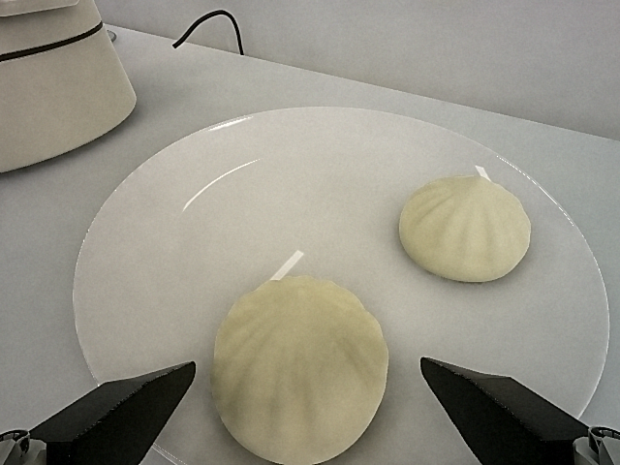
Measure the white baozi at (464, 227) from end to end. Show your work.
True size ≈ 6.4 cm
Edge pixels: (459, 280), (470, 175)
Size in pixels = sqrt((470 - 459)^2 + (280 - 175)^2) = 106 px
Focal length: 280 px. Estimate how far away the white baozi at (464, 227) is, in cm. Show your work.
Distance from the camera = focal length * true size / size in pixels = 280 * 6.4 / 106 = 16.9 cm
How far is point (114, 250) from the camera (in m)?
0.175
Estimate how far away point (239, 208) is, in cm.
22.7
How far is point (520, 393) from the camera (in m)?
0.070
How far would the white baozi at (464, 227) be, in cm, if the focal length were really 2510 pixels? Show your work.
Distance from the camera = focal length * true size / size in pixels = 2510 * 6.4 / 106 = 151.5 cm
